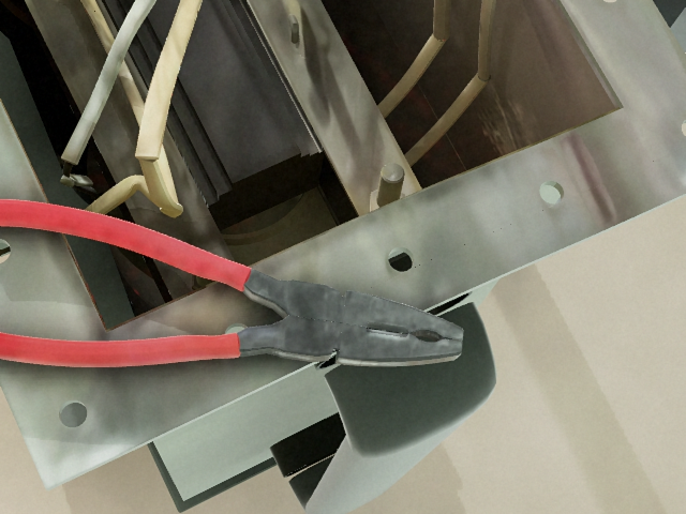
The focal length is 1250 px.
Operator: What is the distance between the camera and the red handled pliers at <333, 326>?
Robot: about 0.520 m
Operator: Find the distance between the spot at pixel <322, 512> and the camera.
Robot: about 1.002 m
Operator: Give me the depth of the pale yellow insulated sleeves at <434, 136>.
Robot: about 0.767 m
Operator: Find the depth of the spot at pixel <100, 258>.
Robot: about 1.280 m
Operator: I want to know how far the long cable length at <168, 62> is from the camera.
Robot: about 0.623 m
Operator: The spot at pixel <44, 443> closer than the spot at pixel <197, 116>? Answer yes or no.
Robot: yes
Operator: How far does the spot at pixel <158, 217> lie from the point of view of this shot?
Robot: about 0.696 m
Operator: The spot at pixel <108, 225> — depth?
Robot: about 0.518 m
